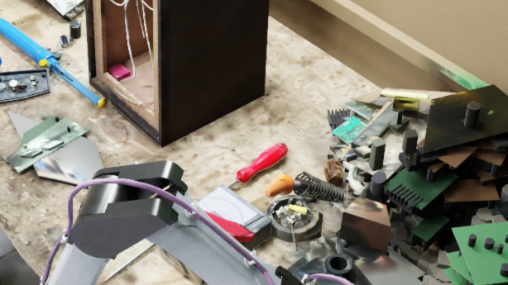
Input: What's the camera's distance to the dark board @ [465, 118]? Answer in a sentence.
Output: In camera coordinates, the dark board @ [465, 118] has a depth of 1.95m.
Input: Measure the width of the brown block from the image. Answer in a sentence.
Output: To fit around the brown block, the fingers should spread 0.07m.
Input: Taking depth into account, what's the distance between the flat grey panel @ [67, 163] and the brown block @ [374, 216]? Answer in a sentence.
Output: The direct distance between the flat grey panel @ [67, 163] and the brown block @ [374, 216] works out to 0.53m.
